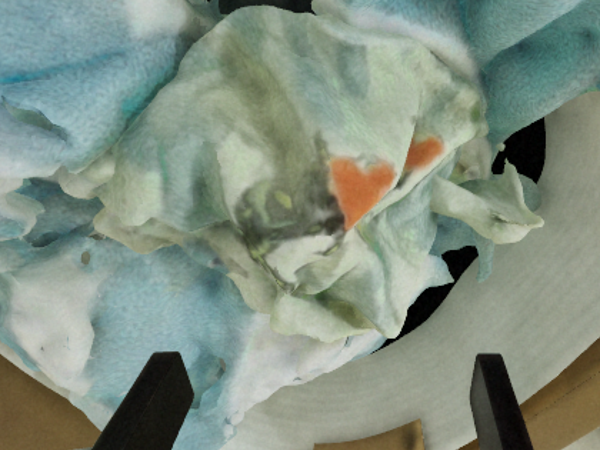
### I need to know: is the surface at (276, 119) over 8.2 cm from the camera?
Yes.

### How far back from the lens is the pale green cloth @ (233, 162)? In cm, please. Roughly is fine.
Approximately 16 cm.

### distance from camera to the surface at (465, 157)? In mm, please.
Approximately 254 mm.

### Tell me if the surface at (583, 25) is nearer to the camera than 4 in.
No.

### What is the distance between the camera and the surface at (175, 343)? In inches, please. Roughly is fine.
Approximately 11 in.

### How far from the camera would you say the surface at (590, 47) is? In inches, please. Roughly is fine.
Approximately 6 in.

